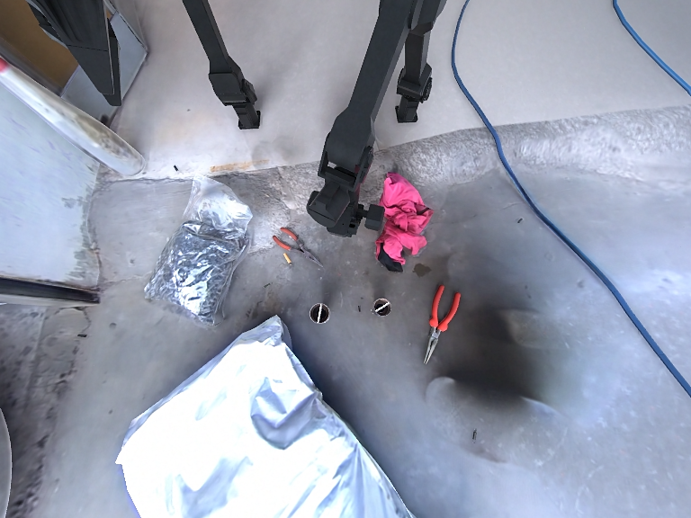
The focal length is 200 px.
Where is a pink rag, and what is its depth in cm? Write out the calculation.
Location: (400, 211)
Opposite edges: (391, 271), (411, 185)
Apparent size = sqrt((411 - 391)**2 + (271 - 185)**2) = 88 px
Real size ~ 24.2 cm
Depth = focal length * real size / apparent size = 200 * 24.2 / 88 = 55.0 cm
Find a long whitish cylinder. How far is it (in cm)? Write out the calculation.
Location: (83, 133)
Opposite edges: (58, 133), (75, 107)
Apparent size = sqrt((75 - 58)**2 + (133 - 107)**2) = 31 px
Real size ~ 6.9 cm
Depth = focal length * real size / apparent size = 200 * 6.9 / 31 = 44.5 cm
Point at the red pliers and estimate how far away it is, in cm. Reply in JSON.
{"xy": [442, 327], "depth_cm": 49.9}
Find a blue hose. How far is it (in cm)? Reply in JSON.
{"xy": [623, 304], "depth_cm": 52.3}
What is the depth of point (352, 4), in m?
0.834
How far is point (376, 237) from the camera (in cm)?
58.4
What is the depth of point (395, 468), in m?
0.430
